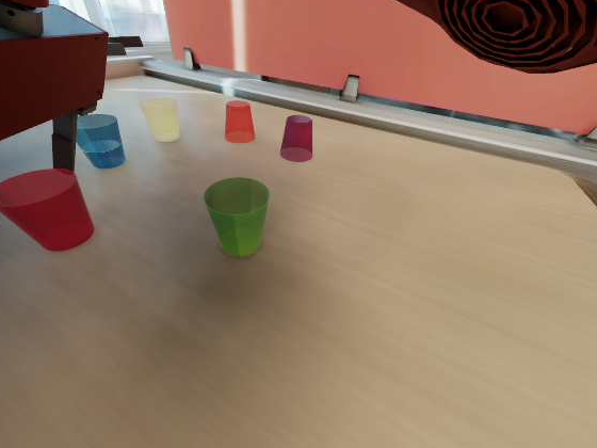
In the depth comparison of the yellow plastic cup near (160,120) and the dark red plastic cup near (54,205), the closer one is the dark red plastic cup.
In the depth comparison of the orange-red plastic cup near (234,131) and the green plastic cup near (231,218), the closer one is the green plastic cup.
In the depth comparison of point (543,5) and the blue plastic cup near (96,140), the closer one is point (543,5).
In the depth comparison of point (65,49) and the purple plastic cup near (300,152), the closer one is point (65,49).
In the depth comparison of point (467,44) and point (570,14), the closer one is point (570,14).
